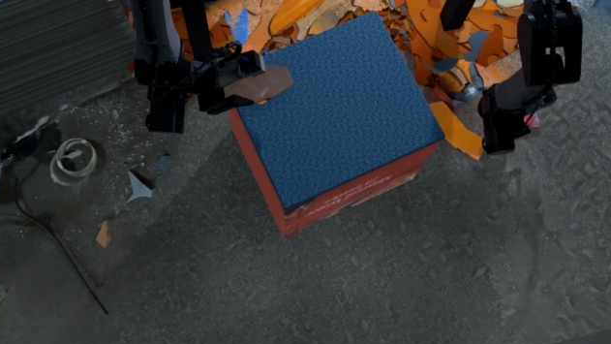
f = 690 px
farther from camera: the tape roll located at (81, 141) than the spot at pixel (312, 79)? yes
Measure the tape roll located at (81, 141) to the red box located at (305, 179), straight line. (in metres) Reply in plain English. The distance of the tape roll located at (81, 141) from the red box located at (305, 179) is about 0.61 meters.
Tell me the distance from the viewpoint to the red box located at (305, 179). (in metres) Reply in plain English. From where the picture was taken, the red box located at (305, 179) is about 1.31 meters away.
If I'm looking through this camera, how far away is the spot at pixel (382, 174) in metres? Reply in plain English. Looking through the camera, the spot at pixel (382, 174) is about 1.42 meters away.
Q: distance between the spot at pixel (382, 174) and the spot at pixel (539, 44) in metres? Reply in plain English. The direct distance between the spot at pixel (382, 174) and the spot at pixel (539, 44) works out to 0.41 meters.
Note to self: check how much farther the spot at pixel (348, 16) is from the camera than the spot at pixel (544, 45). (in metres) Reply in plain English. The camera's distance to the spot at pixel (348, 16) is greater than its distance to the spot at pixel (544, 45) by 0.57 meters.
In three-dimensional space, how far apart are the spot at pixel (544, 45) and the spot at pixel (254, 24) in metres? Reply in plain English. Straight-line distance, the spot at pixel (544, 45) to the spot at pixel (254, 24): 0.79 meters.
does the spot at pixel (199, 63) sit further than 0.7 meters away from the lens yes
